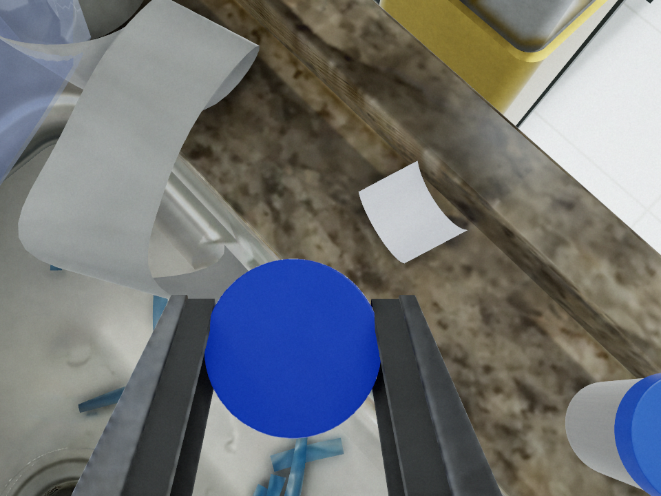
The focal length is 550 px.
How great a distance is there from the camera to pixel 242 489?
38.4 cm

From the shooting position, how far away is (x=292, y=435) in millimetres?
135

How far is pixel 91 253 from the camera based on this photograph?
0.24 m

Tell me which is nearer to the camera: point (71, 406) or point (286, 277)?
point (286, 277)

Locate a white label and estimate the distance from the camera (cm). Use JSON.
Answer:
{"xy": [403, 229], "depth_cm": 26.1}

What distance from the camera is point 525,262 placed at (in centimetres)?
25.5

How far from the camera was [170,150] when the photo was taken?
0.766 feet

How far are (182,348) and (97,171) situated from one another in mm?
136

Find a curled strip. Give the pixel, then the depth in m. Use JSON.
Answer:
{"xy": [158, 94], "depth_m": 0.237}

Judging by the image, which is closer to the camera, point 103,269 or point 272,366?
point 272,366

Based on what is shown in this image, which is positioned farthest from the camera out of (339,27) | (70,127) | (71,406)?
(71,406)

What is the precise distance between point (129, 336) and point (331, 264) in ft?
0.71

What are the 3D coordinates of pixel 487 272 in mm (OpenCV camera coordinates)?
(73, 11, 261)

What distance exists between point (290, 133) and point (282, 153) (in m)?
0.01

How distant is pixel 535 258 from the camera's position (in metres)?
0.24

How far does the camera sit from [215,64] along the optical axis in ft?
0.80

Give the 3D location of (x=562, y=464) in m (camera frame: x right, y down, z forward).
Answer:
(0.100, 0.093, 0.243)

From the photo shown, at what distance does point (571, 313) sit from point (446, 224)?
6.9cm

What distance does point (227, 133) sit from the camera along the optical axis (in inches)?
10.72

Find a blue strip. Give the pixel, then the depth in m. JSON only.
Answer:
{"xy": [85, 406], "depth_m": 0.383}
